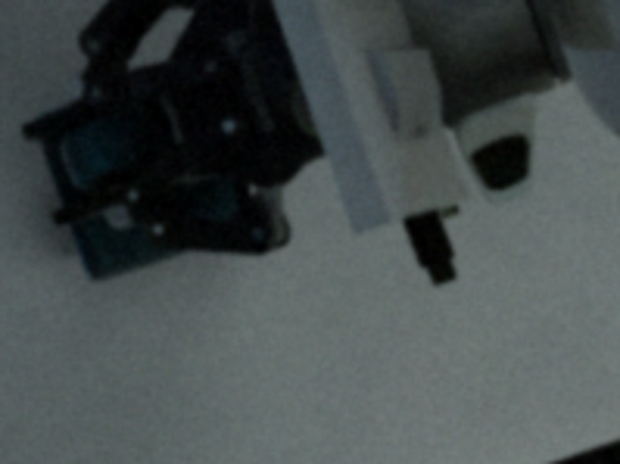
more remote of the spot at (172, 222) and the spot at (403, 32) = The spot at (172, 222).
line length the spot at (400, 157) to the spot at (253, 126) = 0.117 meters.
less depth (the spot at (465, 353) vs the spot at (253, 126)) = The spot at (253, 126).
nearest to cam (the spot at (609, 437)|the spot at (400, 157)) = The spot at (400, 157).
